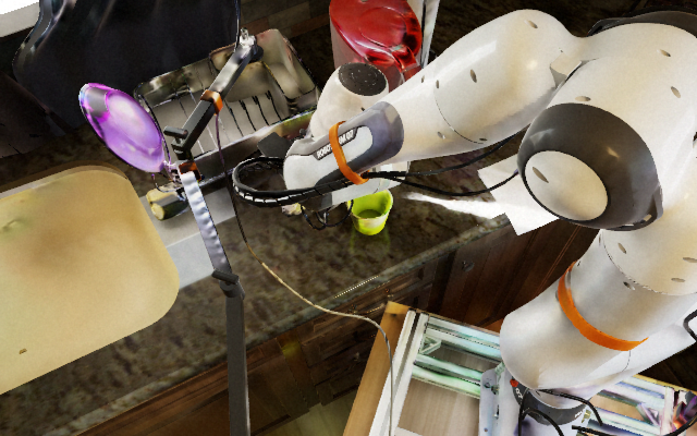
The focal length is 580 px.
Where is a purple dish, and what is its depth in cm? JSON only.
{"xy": [110, 119], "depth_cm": 92.4}
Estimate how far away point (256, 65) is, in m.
1.147
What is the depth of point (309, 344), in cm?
121.8
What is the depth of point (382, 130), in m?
0.617
